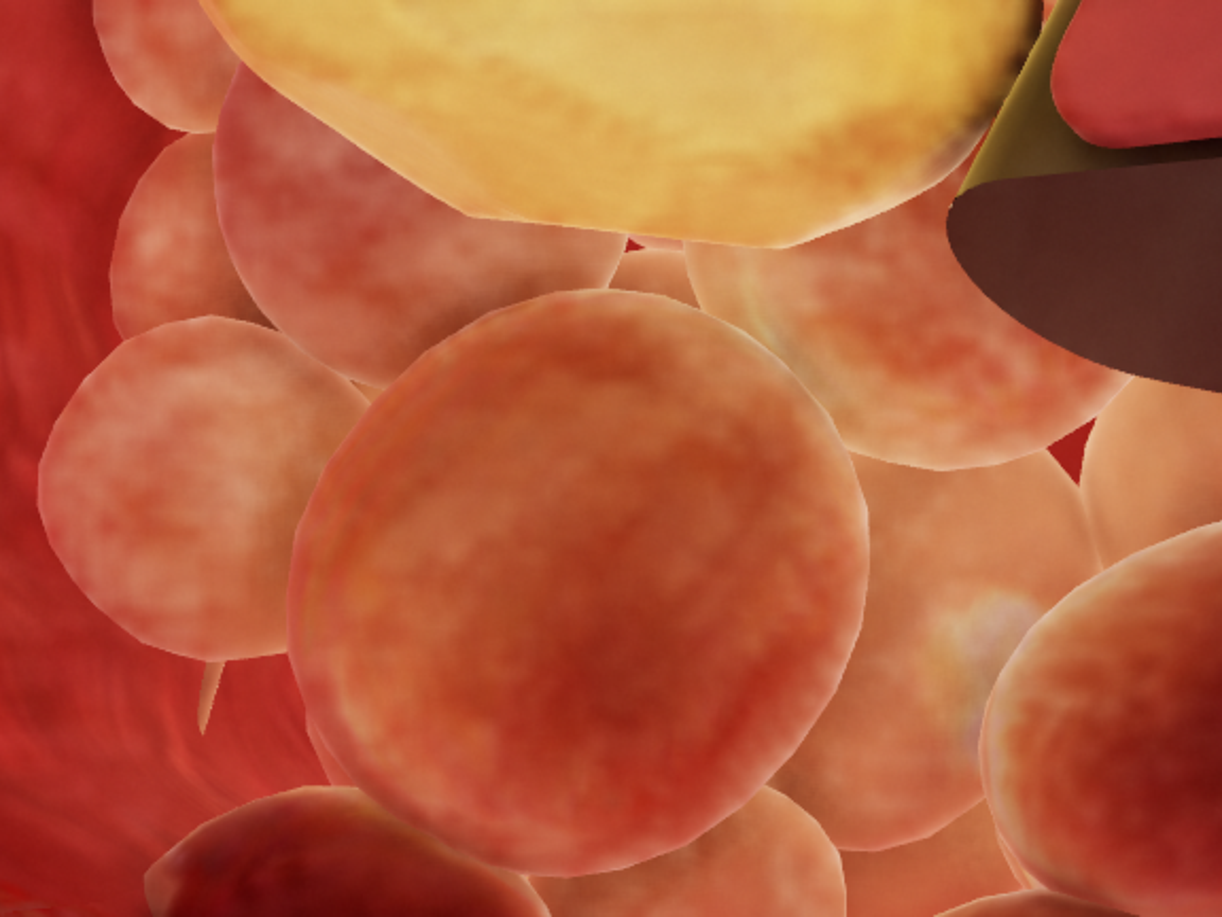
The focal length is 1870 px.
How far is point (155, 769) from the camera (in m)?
0.251
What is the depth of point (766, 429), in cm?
19.9
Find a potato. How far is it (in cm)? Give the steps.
Pixel: (641, 631)
Edge pixels: (400, 821), (759, 342)
Apparent size = √((759 − 400)² + (821 − 342)²) = 599 px
Real size ≈ 6.4 cm
Depth = focal length × real size ÷ apparent size = 1870 × 6.4 ÷ 599 = 20.0 cm
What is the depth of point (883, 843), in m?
0.254
